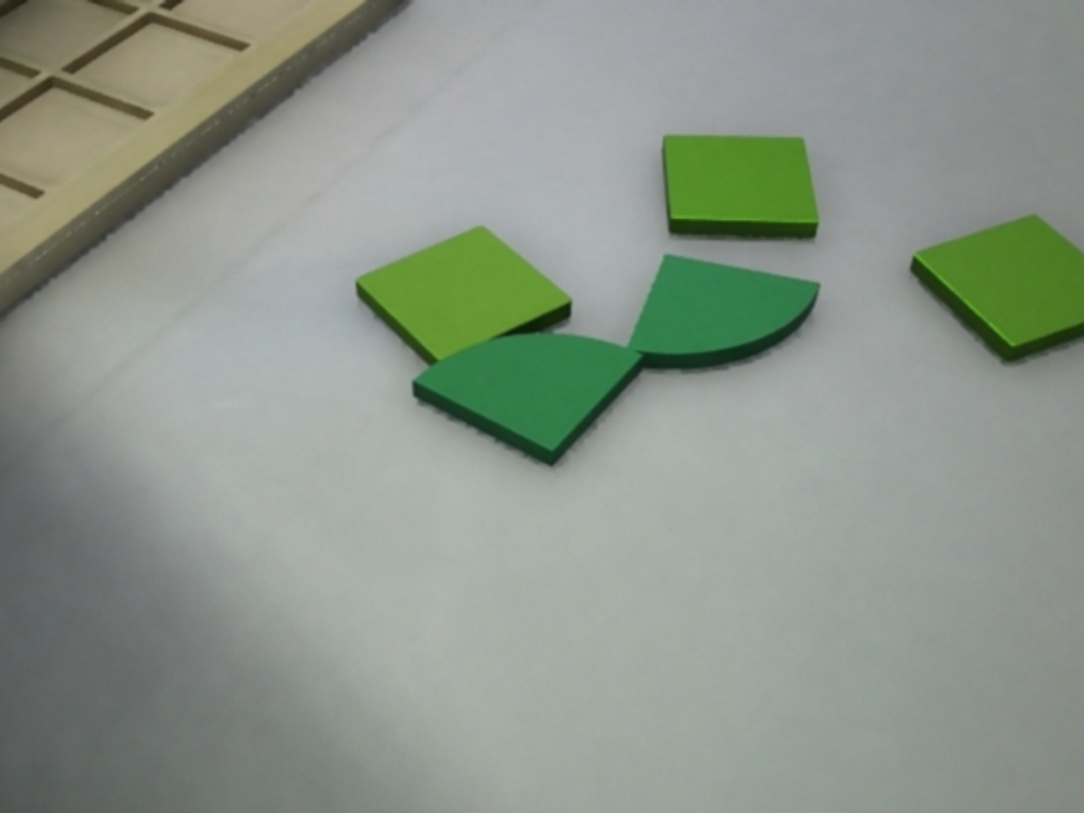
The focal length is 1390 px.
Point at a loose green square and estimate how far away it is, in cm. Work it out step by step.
Pixel: (783, 199)
Edges: (664, 186), (812, 186)
Apparent span = 812 - 664 = 148 px
Actual span: about 2.6 cm
Depth = focal length * actual span / apparent span = 1390 * 2.6 / 148 = 24.4 cm
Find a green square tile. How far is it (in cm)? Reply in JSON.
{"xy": [989, 289], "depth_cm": 22.5}
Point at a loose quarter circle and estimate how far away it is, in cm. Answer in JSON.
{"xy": [541, 418], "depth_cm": 20.7}
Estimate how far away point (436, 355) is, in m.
0.22
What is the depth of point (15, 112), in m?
0.27
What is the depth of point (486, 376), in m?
0.21
